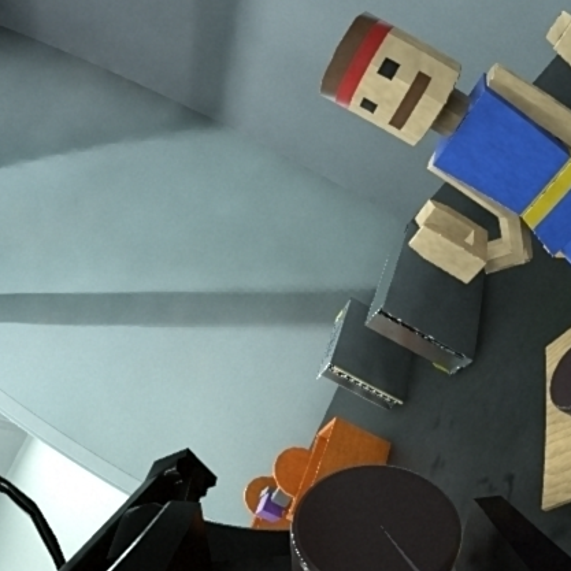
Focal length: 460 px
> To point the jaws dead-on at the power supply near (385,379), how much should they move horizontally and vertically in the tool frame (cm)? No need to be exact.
Aligning the claw with the power supply near (385,379) in the end effector's frame takes 8 cm right and 17 cm down.
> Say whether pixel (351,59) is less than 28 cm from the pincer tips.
Yes.
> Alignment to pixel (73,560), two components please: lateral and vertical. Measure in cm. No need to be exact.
The move is 8 cm left and 4 cm down.
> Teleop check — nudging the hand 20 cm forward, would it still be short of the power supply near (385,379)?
Yes.
